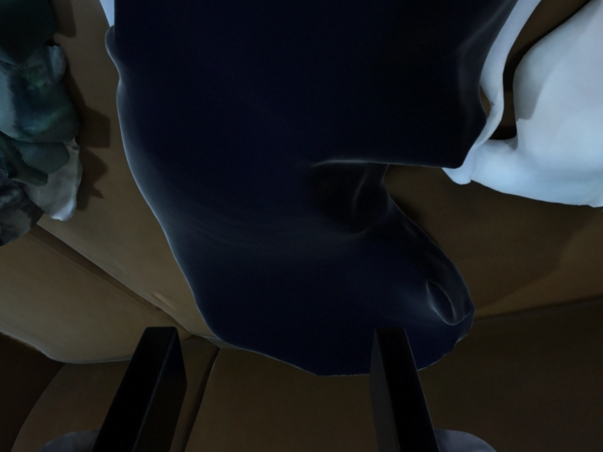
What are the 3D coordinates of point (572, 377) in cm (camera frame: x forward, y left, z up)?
(32.6, -20.3, -11.4)

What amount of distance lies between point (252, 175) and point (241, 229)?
44 millimetres

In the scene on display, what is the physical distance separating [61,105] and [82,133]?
3.3 centimetres

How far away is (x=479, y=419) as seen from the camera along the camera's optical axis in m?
0.348

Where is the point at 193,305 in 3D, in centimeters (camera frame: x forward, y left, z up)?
(52.0, 12.9, -9.5)

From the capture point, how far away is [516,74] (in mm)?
189

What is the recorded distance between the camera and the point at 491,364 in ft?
1.204

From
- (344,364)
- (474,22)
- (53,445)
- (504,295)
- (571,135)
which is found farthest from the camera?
(504,295)

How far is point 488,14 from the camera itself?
128 millimetres

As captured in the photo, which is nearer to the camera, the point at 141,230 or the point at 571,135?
the point at 571,135

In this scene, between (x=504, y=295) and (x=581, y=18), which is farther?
(x=504, y=295)

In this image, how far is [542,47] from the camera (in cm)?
17.8

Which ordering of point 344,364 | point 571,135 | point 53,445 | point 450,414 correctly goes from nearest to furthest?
1. point 53,445
2. point 571,135
3. point 344,364
4. point 450,414

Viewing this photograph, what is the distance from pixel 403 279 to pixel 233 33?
0.162m

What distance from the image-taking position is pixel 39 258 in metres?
0.543

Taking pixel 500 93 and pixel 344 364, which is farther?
pixel 344 364

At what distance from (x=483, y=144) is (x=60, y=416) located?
35.01 inches

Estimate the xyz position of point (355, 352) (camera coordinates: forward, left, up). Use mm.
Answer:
(293, -37, -85)

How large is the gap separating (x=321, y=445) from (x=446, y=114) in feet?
1.231

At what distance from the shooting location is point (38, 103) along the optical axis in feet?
0.888

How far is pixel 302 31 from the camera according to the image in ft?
0.410

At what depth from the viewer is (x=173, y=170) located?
0.202 meters

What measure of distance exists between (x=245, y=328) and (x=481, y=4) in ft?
0.771
